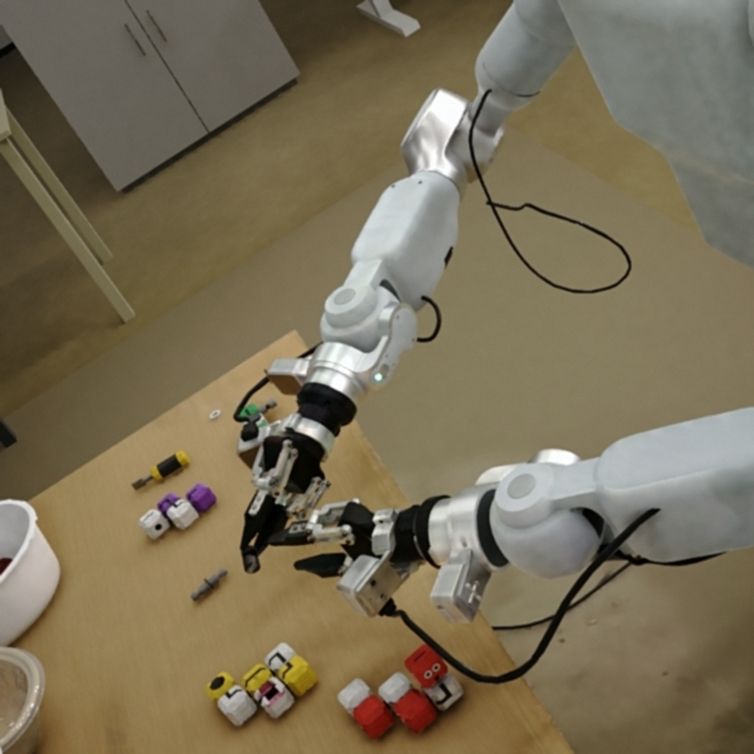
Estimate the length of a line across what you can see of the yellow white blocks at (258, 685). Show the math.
Physical size ≈ 9.2 cm
Edge pixels: (226, 715), (295, 653)
Size in the image = √((295 − 226)² + (715 − 653)²) = 93 px
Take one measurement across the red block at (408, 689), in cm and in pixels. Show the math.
Physical size ≈ 10.2 cm
Edge pixels: (360, 726), (444, 663)
Size in the image = √((444 − 360)² + (726 − 663)²) = 105 px
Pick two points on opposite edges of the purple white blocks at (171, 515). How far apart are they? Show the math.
Physical size ≈ 10.0 cm
Edge pixels: (149, 536), (206, 485)
Size in the image = √((206 − 149)² + (536 − 485)²) = 76 px
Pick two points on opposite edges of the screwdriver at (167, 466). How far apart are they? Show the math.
Physical size ≈ 8.9 cm
Edge pixels: (133, 487), (187, 455)
Size in the image = √((187 − 133)² + (487 − 455)²) = 63 px
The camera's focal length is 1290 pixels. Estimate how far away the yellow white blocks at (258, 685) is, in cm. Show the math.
Distance from the camera = focal length × physical size / size in the image = 1290 × 9.2 / 93 = 127.6 cm
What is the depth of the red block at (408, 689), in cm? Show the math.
Distance from the camera = focal length × physical size / size in the image = 1290 × 10.2 / 105 = 125.3 cm
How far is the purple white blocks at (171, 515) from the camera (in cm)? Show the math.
Distance from the camera = focal length × physical size / size in the image = 1290 × 10.0 / 76 = 169.7 cm
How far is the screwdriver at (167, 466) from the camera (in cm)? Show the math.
Distance from the camera = focal length × physical size / size in the image = 1290 × 8.9 / 63 = 182.2 cm
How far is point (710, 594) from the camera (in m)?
2.161
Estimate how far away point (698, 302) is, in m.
2.818
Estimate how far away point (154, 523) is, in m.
1.667
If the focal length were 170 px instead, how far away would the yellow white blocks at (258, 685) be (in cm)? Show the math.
Distance from the camera = focal length × physical size / size in the image = 170 × 9.2 / 93 = 16.8 cm
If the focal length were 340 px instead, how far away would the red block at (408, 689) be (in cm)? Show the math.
Distance from the camera = focal length × physical size / size in the image = 340 × 10.2 / 105 = 33.0 cm
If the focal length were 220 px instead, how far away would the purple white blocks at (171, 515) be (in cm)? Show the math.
Distance from the camera = focal length × physical size / size in the image = 220 × 10.0 / 76 = 28.9 cm
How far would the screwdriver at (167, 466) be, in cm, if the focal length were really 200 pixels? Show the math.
Distance from the camera = focal length × physical size / size in the image = 200 × 8.9 / 63 = 28.3 cm
